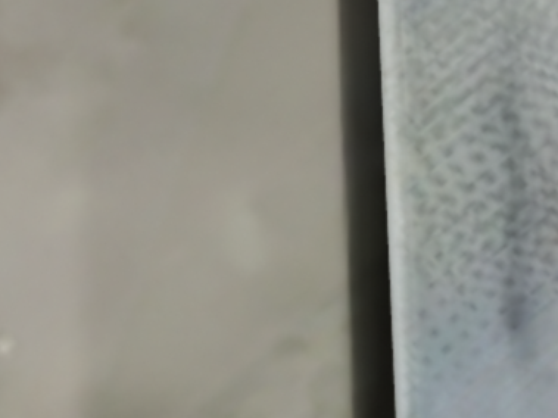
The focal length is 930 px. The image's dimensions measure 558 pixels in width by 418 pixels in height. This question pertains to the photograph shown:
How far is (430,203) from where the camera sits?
9.7 cm

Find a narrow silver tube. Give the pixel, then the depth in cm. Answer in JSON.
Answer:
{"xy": [513, 155], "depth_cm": 9.5}

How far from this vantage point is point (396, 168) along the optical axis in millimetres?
98

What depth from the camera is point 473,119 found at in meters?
0.096

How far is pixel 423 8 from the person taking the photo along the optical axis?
0.316 feet

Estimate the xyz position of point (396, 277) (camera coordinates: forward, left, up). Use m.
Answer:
(0.098, -0.013, -0.007)

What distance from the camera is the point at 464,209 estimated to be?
9.6 centimetres

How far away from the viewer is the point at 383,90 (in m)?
0.099

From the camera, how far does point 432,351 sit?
0.319ft

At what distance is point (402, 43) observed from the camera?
0.097 metres
